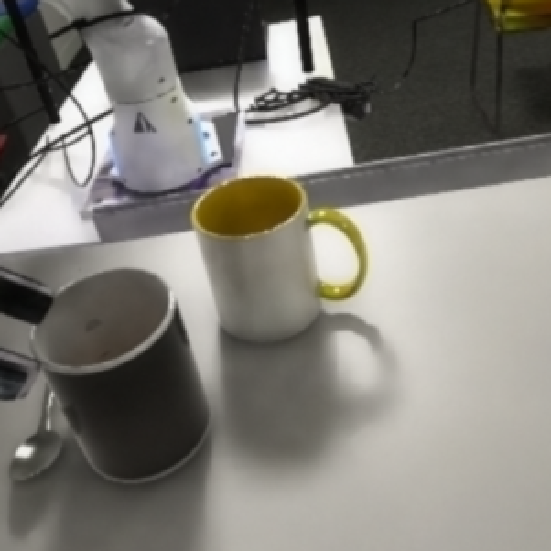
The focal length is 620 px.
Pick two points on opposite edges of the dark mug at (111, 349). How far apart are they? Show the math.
True size ~ 13.0 cm
Edges: (87, 276), (154, 479)
Size in pixels = sqrt((154 - 87)**2 + (479 - 276)**2) = 214 px
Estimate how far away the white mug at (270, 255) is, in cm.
43.3
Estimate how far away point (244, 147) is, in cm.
105.0
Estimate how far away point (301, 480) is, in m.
0.35
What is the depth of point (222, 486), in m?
0.36
